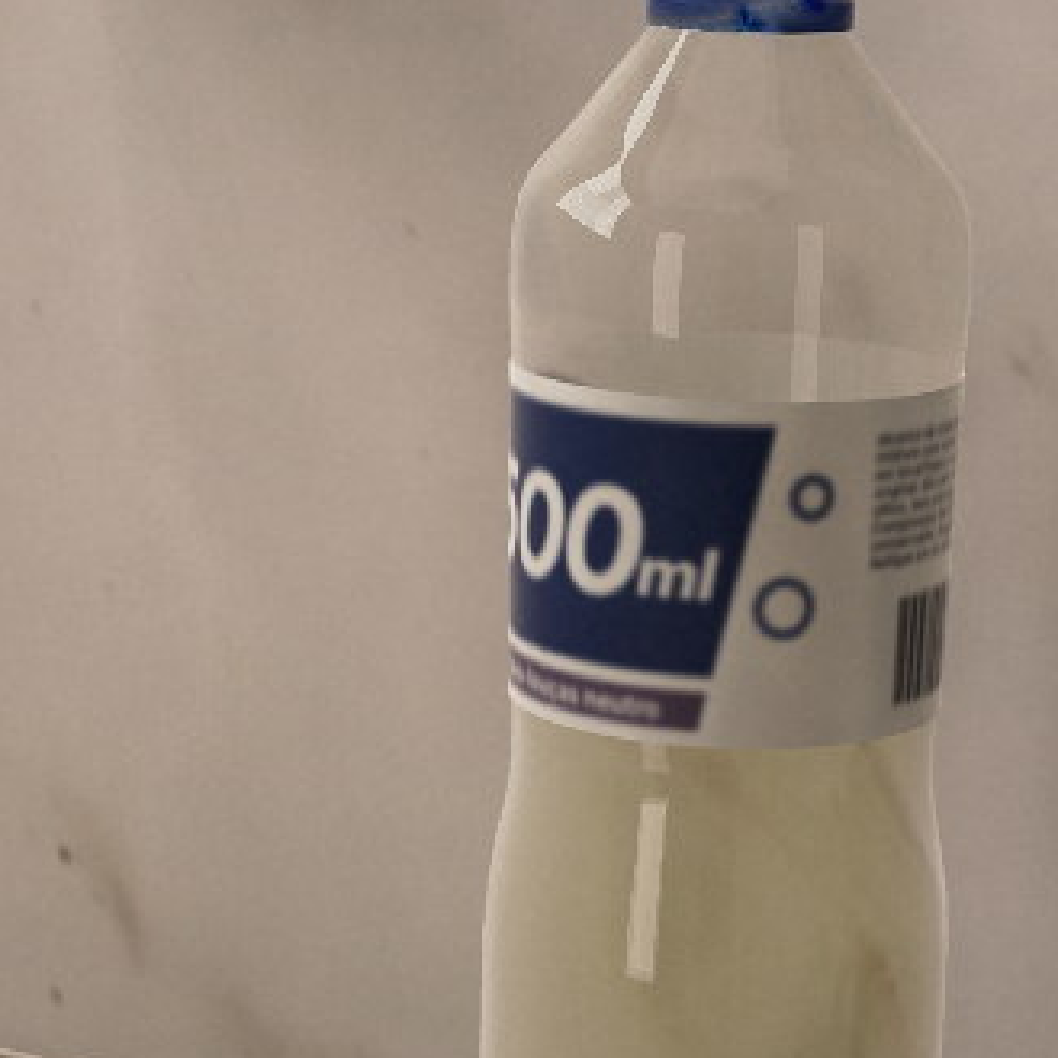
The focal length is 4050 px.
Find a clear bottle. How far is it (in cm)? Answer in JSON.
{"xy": [647, 532], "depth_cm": 49.7}
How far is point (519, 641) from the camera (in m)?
0.52
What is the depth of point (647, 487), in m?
0.50
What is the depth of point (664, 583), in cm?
49.7
